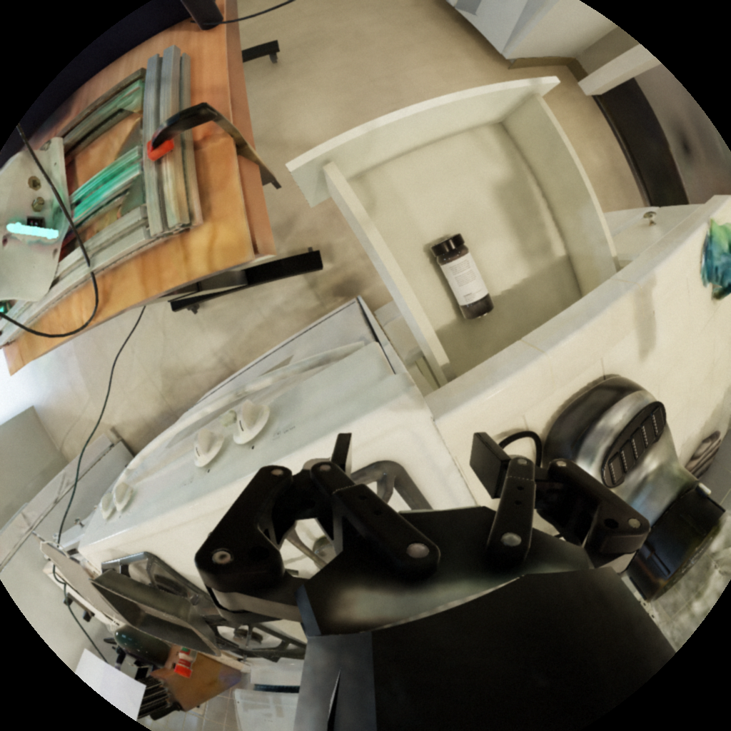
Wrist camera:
Order the spot at (285, 653) and the dark baking tray at (134, 595) by distance to the camera: which is closest? Answer: dark baking tray at (134, 595)
Is the spot at (206, 98) in front of the spot at (322, 278), as seen from the camera? Answer: Yes
Distance from the dark baking tray at (134, 595) to the black capped spice jar at (457, 271), in m? A rough figure will do. Just the number. Answer: 0.69
At what distance from the camera does the black capped spice jar at (457, 271) appear, in m? A rough figure will do. Just the number. Answer: 0.33
Which object lies further away from the lens, the spot at (582, 550) or the spot at (358, 320)? Answer: spot at (358, 320)
Check: the spot at (171, 446) nearer than 0.32 m to camera? Answer: No
